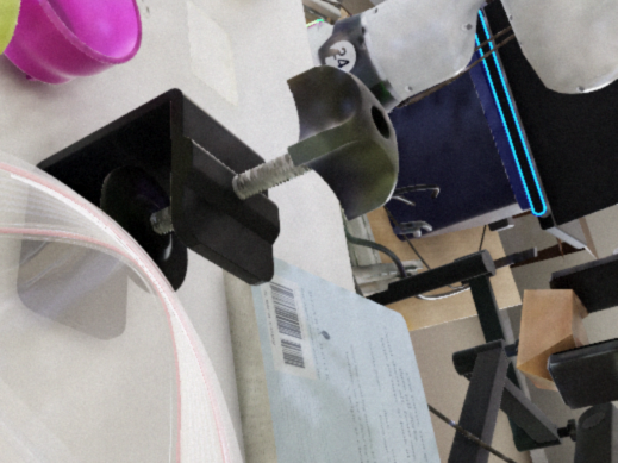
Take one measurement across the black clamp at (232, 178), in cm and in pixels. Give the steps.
Physical size ~ 5.6 cm
Opposite edges: (186, 95), (272, 249)
Size in the image = sqrt((272 - 186)**2 + (249 - 95)**2) = 176 px
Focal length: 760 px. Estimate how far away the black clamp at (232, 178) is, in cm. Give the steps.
Distance = focal length * physical size / size in the image = 760 * 5.6 / 176 = 24.2 cm
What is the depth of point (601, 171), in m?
1.040
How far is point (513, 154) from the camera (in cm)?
109.6
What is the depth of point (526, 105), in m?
1.126
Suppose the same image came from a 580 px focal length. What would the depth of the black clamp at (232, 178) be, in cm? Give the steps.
Distance = focal length * physical size / size in the image = 580 * 5.6 / 176 = 18.5 cm
